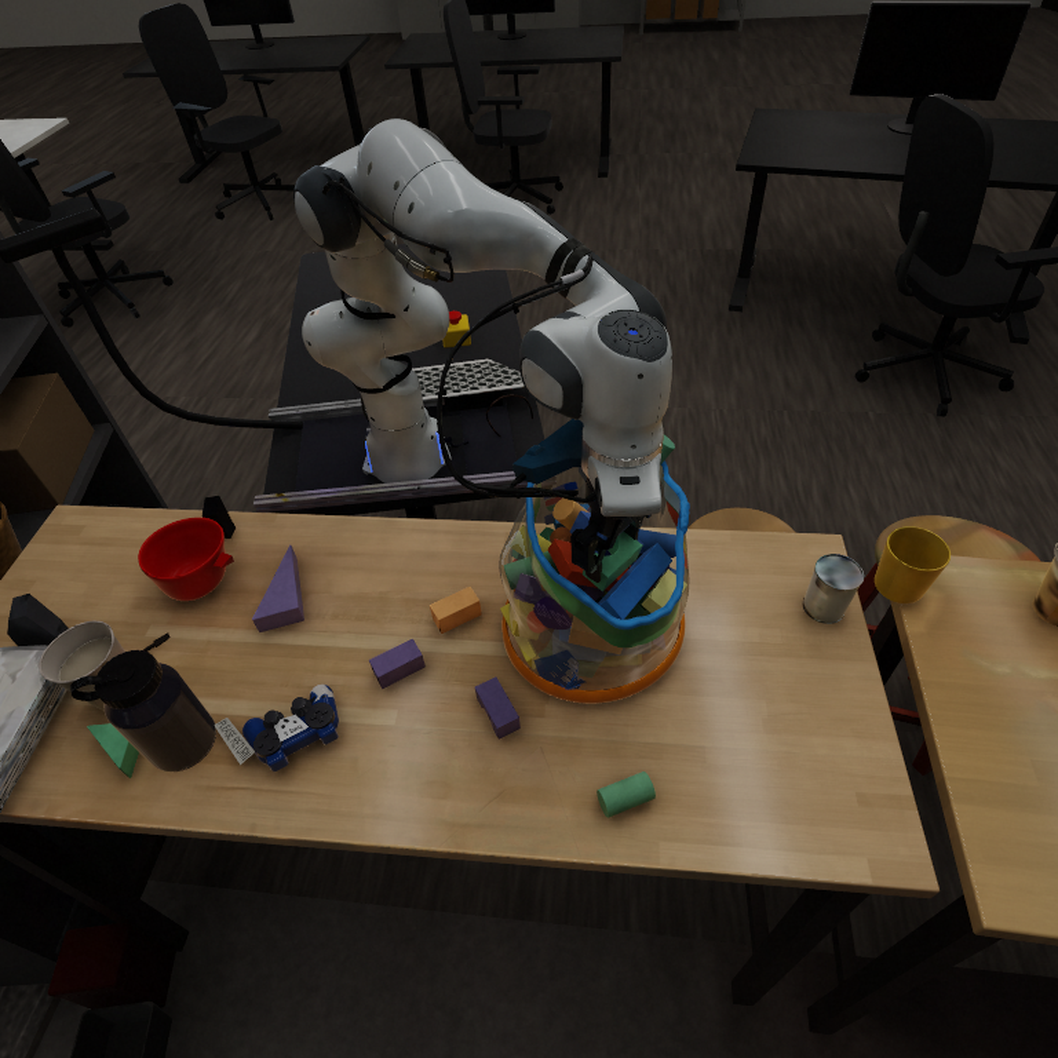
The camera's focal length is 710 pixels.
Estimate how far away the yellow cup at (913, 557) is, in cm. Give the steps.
Actual size ≈ 12.6 cm
Endpoints: (892, 601), (928, 530)
Apparent size = √((928 - 892)² + (601 - 530)²) = 80 px
Depth = focal length × actual size / apparent size = 710 × 12.6 / 80 = 111.8 cm
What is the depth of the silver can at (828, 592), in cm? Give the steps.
Actual size ≈ 11.4 cm
Endpoints: (815, 619), (847, 556)
Apparent size = √((847 - 815)² + (619 - 556)²) = 71 px
Depth = focal length × actual size / apparent size = 710 × 11.4 / 71 = 114.0 cm
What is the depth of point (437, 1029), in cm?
163.7
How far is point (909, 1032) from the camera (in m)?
1.585
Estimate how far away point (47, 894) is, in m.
1.590
